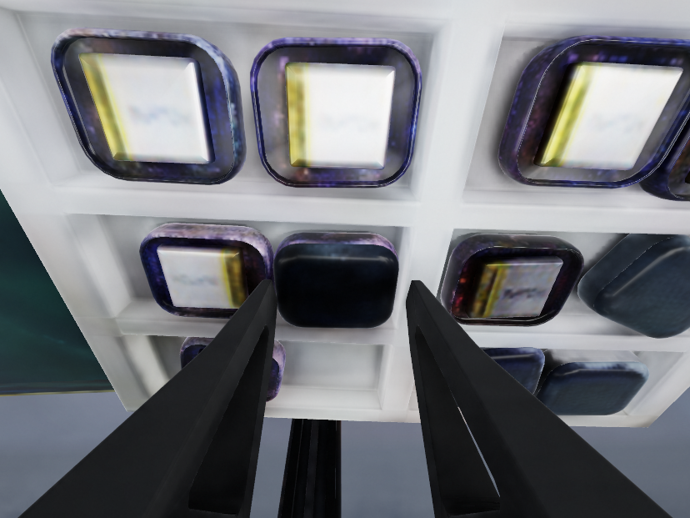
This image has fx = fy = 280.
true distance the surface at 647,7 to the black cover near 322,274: 108 millimeters
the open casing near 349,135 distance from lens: 79 millimeters
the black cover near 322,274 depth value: 99 millimeters
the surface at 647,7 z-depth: 66 millimeters
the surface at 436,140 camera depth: 81 millimeters
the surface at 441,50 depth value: 73 millimeters
